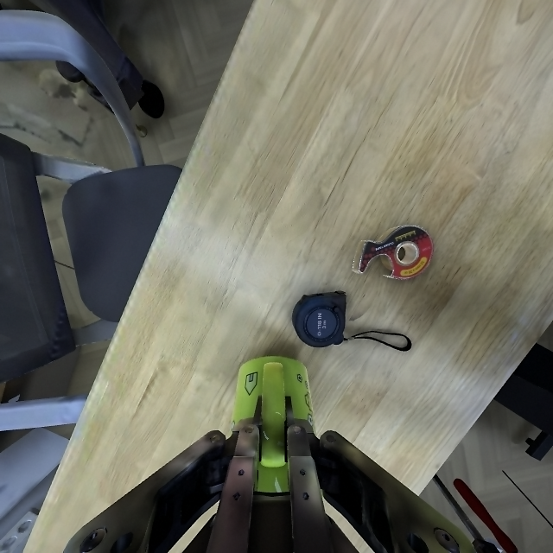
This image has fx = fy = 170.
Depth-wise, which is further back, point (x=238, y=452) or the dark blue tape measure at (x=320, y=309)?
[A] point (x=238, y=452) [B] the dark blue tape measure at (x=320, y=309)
[B]

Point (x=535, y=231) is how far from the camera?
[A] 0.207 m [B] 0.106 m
[A]

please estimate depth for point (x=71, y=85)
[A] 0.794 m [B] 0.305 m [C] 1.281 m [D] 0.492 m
[A]

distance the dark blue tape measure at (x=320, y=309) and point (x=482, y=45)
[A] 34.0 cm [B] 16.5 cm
[A]

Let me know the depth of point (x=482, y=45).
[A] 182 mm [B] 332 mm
[A]

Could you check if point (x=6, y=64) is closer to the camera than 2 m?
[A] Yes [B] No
[A]

